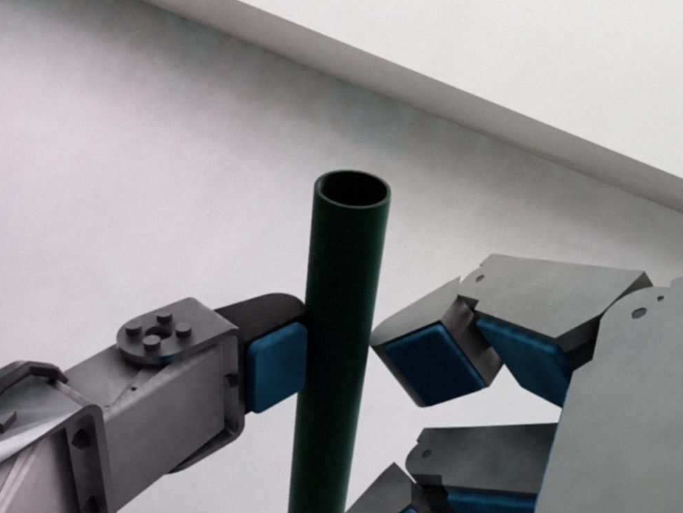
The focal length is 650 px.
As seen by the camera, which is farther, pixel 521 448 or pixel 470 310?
pixel 470 310

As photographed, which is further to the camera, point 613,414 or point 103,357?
point 103,357

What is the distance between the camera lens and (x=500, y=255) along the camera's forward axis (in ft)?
0.569

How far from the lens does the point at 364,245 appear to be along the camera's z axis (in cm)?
15.7

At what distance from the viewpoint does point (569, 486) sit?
93 mm

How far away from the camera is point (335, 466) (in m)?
0.205

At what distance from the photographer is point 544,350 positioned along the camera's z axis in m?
0.129

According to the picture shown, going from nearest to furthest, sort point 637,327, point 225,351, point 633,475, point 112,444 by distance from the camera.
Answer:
point 633,475 < point 637,327 < point 112,444 < point 225,351

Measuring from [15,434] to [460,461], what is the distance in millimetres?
102

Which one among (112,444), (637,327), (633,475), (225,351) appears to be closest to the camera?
(633,475)

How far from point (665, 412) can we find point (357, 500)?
0.343 feet

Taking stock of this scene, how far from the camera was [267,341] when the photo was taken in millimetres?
163

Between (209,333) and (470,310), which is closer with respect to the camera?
(209,333)

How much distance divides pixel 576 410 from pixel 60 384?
0.320 feet

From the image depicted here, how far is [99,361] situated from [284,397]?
0.050 m

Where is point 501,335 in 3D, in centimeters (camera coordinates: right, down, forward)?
(3.6, 1.8, 14.5)

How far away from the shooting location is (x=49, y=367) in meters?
0.129

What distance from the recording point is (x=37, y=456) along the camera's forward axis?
119mm

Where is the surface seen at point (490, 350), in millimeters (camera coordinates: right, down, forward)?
(41, 26, 175)

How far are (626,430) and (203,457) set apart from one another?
10.6 centimetres

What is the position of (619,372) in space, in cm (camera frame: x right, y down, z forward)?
(4.6, 1.9, 10.6)

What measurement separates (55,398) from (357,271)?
7.2 cm

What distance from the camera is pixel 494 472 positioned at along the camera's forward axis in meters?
0.153
